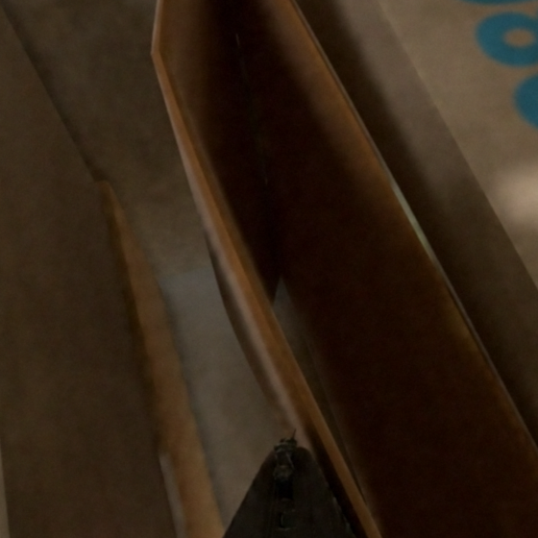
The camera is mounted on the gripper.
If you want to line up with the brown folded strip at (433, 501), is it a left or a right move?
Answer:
Right
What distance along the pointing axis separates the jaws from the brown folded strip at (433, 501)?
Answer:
8.1 cm
